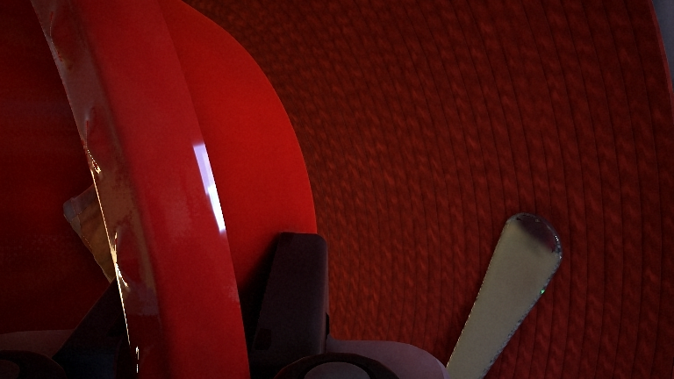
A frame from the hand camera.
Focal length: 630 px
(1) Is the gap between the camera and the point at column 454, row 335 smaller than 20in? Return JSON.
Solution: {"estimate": true}
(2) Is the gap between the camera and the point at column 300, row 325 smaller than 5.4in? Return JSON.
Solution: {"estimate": true}
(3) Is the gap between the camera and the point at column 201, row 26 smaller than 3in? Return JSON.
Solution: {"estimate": false}
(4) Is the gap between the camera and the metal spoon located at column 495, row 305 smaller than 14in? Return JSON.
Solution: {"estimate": true}
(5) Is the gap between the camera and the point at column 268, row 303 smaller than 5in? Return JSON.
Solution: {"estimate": true}
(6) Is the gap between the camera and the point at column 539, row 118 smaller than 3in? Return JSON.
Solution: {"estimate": false}
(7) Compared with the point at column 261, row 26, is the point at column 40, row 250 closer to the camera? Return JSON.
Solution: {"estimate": true}
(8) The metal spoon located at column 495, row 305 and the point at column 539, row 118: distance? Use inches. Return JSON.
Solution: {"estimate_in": 1.9}
